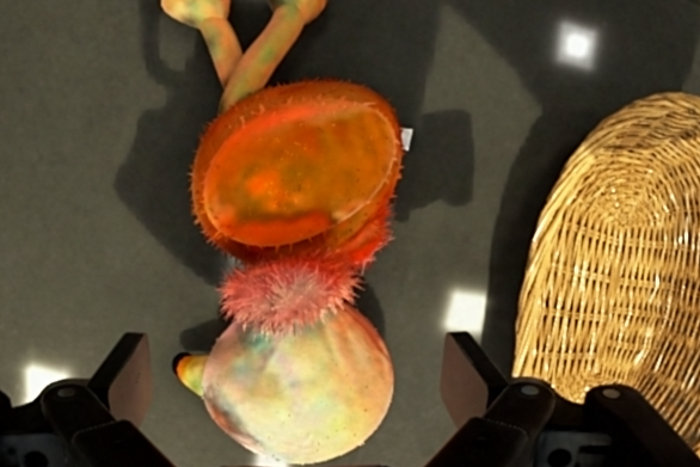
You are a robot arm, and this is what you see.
vertical offset, wrist-cam image, gripper line to the basket located at (662, 129)
A rough figure will do.
Up by 7 centimeters
As seen by the hand camera, should the hand move up or down to line up on point (637, 69)?
Up
Is the pointing axis of your fingers within 4 centimeters of point (287, 169)? True or false?
False
If we only count the gripper's forward direction, how far is the basket located at (662, 129) from the fingertips? A rough figure will do.
Roughly 7 centimeters
Euclidean distance, fingertips → point (655, 299)? A rough figure will do.
Roughly 24 centimeters
Before grasping the basket located at (662, 129), should you move the gripper right? True or false?
True
